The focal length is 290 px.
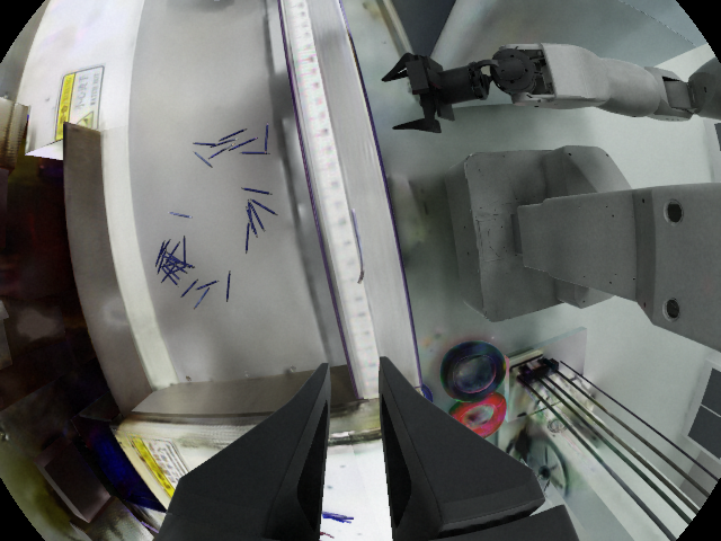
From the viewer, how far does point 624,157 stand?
0.941 metres

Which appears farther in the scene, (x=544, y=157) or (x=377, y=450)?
(x=544, y=157)

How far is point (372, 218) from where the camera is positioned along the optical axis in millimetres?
146

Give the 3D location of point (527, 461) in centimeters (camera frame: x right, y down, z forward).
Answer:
(94.6, 107.9, 117.1)

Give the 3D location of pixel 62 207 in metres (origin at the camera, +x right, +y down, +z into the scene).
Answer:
(-0.356, -0.075, 0.202)

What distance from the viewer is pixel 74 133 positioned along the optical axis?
0.131 meters

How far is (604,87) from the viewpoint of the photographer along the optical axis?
252 mm

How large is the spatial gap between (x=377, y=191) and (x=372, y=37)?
114.7cm

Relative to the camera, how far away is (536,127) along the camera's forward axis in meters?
0.931

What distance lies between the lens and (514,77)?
28.0cm

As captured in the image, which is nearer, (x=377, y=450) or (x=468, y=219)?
(x=377, y=450)

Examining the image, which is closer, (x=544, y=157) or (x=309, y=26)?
(x=309, y=26)

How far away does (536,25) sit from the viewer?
352 mm

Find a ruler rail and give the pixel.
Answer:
(339,182)

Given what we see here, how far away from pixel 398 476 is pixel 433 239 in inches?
38.04

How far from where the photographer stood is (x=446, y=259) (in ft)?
3.293

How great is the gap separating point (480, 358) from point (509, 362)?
139 mm

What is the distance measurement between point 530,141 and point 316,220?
117.7 centimetres
